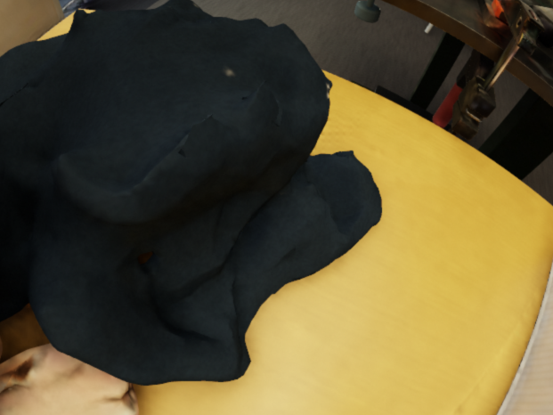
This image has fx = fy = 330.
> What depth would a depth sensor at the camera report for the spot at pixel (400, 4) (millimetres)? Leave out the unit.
242
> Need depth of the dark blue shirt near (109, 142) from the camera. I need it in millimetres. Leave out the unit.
84
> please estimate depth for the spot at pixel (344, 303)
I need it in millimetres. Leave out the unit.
198
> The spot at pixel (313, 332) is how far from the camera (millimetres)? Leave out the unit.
186
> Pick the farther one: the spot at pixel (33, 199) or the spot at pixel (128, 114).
spot at pixel (33, 199)
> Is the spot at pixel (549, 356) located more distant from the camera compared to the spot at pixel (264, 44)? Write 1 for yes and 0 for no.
1
